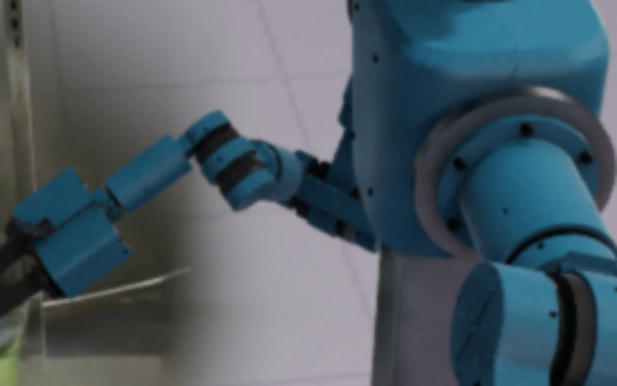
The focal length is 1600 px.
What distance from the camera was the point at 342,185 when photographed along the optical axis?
6.489ft

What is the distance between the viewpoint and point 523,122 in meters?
1.34

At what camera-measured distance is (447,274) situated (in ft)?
5.18

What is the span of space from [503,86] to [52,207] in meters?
0.59

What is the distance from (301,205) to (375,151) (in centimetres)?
51.7

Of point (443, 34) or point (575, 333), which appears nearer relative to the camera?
point (575, 333)

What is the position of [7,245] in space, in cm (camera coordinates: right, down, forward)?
(-33.1, 5.8, 174.9)

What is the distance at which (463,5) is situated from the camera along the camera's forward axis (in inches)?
56.19

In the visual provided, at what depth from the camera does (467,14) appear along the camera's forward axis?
55.64 inches

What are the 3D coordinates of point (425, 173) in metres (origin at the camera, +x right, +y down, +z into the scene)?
(0.099, -0.016, 1.367)

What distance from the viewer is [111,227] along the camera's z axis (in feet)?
5.52

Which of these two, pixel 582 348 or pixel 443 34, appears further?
pixel 443 34

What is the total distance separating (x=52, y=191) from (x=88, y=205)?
0.07 meters

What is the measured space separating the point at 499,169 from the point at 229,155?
0.46 metres

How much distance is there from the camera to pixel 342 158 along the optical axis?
1.97m

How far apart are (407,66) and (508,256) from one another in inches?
8.07

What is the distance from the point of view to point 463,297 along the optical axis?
1.22 meters

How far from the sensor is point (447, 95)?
136.6 centimetres

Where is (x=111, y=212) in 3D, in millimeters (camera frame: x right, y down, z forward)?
(-213, 21, 1721)

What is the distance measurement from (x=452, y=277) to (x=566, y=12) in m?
0.30

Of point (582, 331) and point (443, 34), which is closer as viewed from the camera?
point (582, 331)
